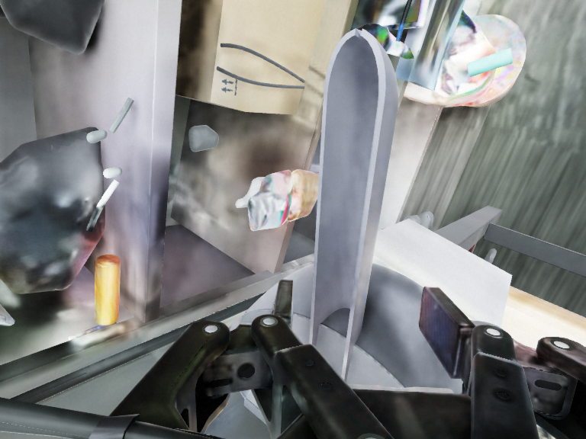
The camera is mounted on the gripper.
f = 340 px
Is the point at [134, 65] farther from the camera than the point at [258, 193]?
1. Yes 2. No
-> 2
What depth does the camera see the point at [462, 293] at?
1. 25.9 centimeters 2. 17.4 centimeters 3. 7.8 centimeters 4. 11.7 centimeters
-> 1
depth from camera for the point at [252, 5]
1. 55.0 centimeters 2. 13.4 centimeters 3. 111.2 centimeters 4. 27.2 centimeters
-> 1
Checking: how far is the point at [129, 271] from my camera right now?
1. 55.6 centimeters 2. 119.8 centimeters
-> 1
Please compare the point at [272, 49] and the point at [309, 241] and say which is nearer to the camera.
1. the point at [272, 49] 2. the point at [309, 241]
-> 1
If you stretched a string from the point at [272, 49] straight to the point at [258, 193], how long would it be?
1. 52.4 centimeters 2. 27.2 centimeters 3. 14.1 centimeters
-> 2
